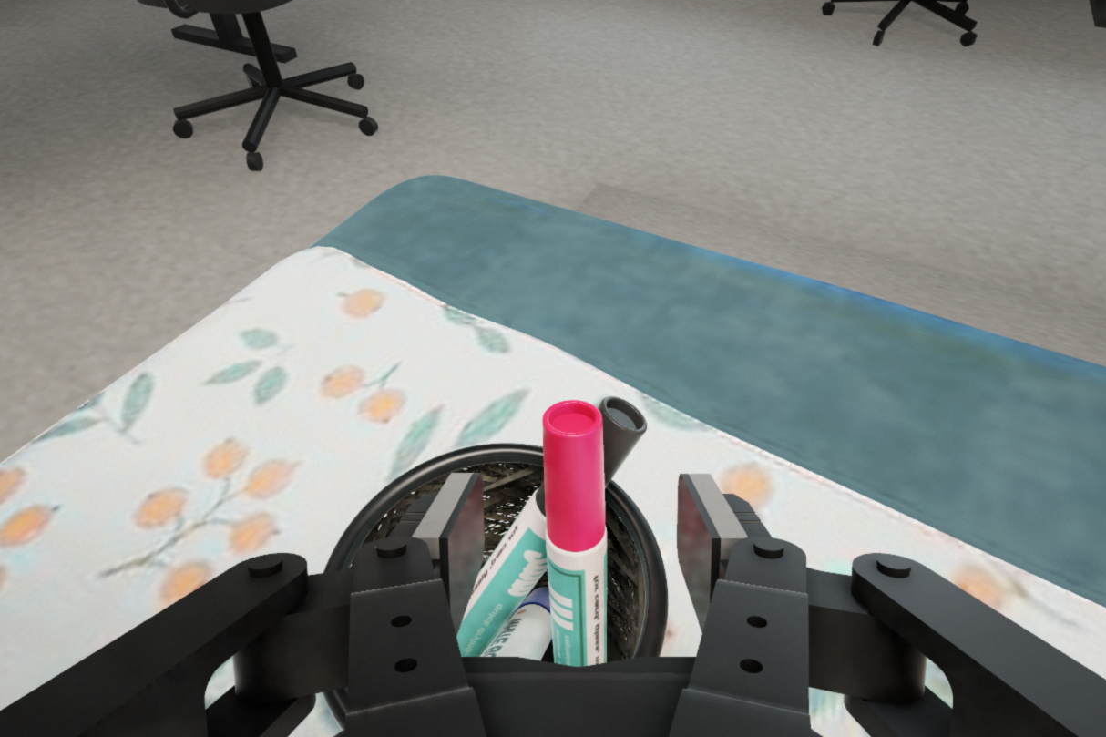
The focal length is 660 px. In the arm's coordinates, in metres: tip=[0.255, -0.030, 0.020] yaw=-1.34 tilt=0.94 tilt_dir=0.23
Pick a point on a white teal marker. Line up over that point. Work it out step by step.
White teal marker: pixel (573, 616)
Spot straight below the gripper: (580, 568)
Gap right in the picture ≈ -0.001 m
Gap up in the picture ≈ -0.005 m
Picture right, in the arm's axes = (cos(yaw), sin(yaw)) = (cos(-1.34), sin(-1.34)) = (0.229, -0.973)
Picture up, in the arm's axes = (-sin(yaw), cos(yaw)) = (0.973, 0.229)
Move = gap right × picture right + gap up × picture up = -0.001 × (0.229, -0.973) + (-0.005) × (0.973, 0.229) = (-0.005, 0.000) m
Goal = tip + move = (0.255, -0.030) + (-0.005, 0.000) = (0.250, -0.030) m
Length of the move = √((-0.005)² + 0.000²) = 0.005 m
Lined up before the move (within 0.02 m)? 0.005 < 0.02, so yes
